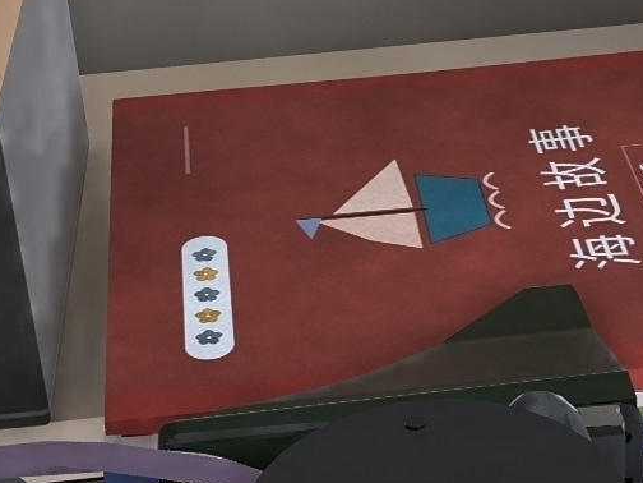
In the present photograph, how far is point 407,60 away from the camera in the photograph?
0.672 m

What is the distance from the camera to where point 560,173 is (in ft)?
1.724

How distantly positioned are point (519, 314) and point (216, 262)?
0.284 ft

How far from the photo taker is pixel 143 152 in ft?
1.804

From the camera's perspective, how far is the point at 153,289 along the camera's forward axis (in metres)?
0.487

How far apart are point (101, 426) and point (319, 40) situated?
0.226m

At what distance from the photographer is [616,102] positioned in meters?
0.558

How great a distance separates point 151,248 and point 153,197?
27mm

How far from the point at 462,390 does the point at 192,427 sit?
57mm

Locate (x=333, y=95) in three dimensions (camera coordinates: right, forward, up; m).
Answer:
(0.004, 0.574, 0.044)

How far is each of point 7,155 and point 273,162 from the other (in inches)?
3.98

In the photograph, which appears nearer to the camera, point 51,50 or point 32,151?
point 32,151

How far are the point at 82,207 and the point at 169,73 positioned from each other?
0.097 m

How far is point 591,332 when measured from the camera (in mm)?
440

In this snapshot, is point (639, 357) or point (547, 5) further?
point (547, 5)

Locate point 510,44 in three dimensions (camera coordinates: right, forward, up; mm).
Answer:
(68, 678, 71)

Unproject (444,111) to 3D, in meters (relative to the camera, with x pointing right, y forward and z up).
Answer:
(0.036, 0.561, 0.038)

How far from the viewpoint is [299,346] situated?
0.462 metres

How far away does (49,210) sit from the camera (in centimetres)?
52.2

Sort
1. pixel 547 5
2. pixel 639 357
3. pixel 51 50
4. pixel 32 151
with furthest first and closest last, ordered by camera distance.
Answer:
pixel 547 5 > pixel 51 50 > pixel 32 151 > pixel 639 357

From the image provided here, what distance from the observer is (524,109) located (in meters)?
0.559

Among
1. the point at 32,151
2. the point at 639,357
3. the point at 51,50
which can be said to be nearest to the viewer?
the point at 639,357
